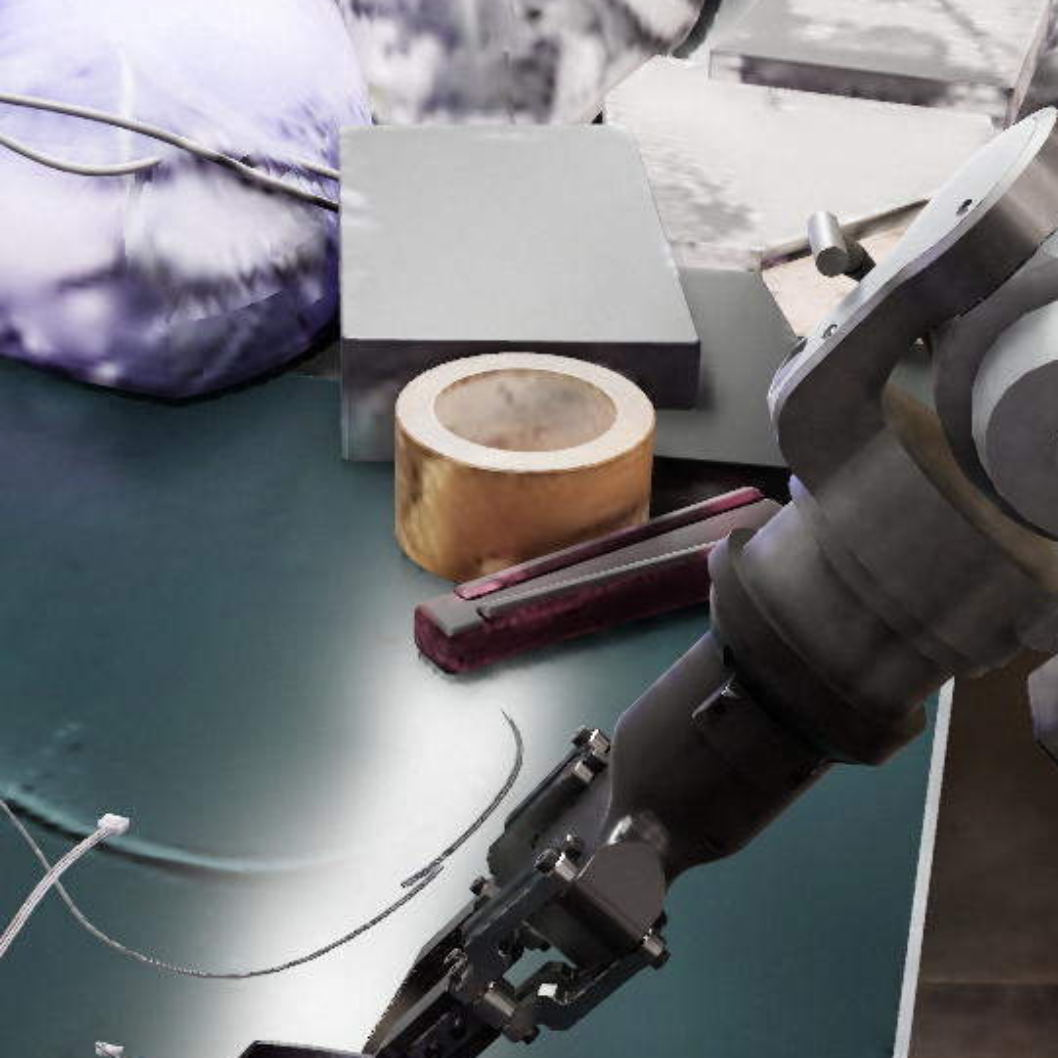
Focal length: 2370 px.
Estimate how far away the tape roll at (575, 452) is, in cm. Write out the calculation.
Physical span: about 10.9 cm
Edge pixels: (395, 469), (651, 469)
Apparent span = 651 - 395 = 256 px
Depth = focal length * physical span / apparent span = 2370 * 10.9 / 256 = 100.9 cm
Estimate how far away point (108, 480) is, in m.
1.070
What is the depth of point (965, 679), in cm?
177.4
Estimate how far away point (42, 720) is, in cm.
91.0
